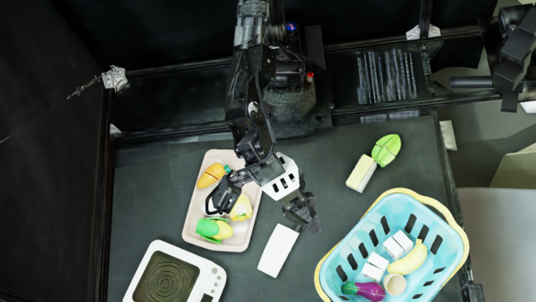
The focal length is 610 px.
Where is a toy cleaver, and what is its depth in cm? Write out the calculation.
Location: (274, 259)
Edges: (264, 273), (288, 228)
Apparent span = sqrt((288 - 264)^2 + (273 - 228)^2) = 51 px
Actual span ≈ 10.5 cm
Distance from the camera = focal length * actual span / apparent span = 610 * 10.5 / 51 = 125.6 cm
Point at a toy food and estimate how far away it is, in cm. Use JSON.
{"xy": [203, 183], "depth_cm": 133.1}
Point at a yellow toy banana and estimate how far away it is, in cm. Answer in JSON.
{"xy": [412, 265], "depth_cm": 118.1}
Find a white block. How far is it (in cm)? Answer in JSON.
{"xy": [377, 260], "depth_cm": 118.7}
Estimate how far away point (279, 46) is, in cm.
120.9
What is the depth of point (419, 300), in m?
1.08
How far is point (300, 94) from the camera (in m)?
1.28
